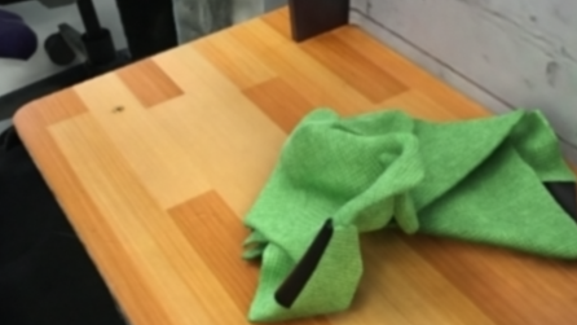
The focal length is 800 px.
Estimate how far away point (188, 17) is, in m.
1.068
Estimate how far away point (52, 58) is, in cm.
177.1
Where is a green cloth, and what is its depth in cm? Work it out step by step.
Location: (450, 180)
Opposite edges: (248, 227), (562, 158)
Size in pixels = √((562 - 248)² + (227 - 158)²) = 321 px
Physical size ≈ 17.3 cm
Distance from the camera = focal length × physical size / size in pixels = 800 × 17.3 / 321 = 43.1 cm
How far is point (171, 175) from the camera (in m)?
0.479
